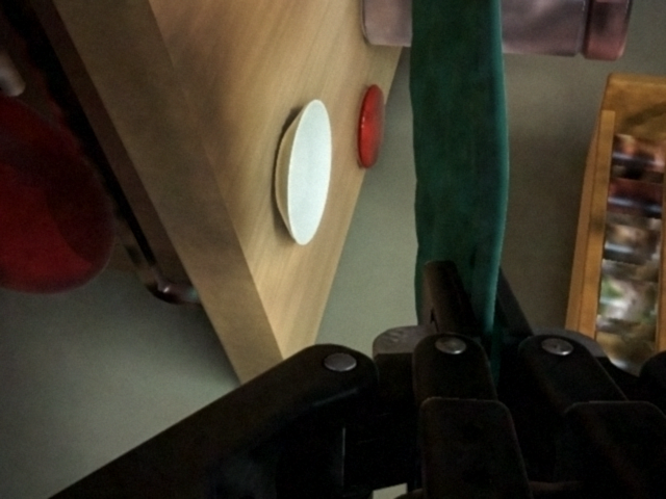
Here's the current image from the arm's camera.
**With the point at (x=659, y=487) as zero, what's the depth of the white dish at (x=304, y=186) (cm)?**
43.8

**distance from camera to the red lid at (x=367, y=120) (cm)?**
66.1

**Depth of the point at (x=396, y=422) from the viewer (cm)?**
11.8

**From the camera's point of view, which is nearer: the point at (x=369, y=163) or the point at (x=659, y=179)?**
point at (x=659, y=179)

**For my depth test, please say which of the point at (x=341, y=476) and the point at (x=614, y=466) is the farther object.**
point at (x=341, y=476)

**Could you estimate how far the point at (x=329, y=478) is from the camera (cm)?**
12.0

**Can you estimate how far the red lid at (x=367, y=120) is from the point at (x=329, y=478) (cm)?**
56.1

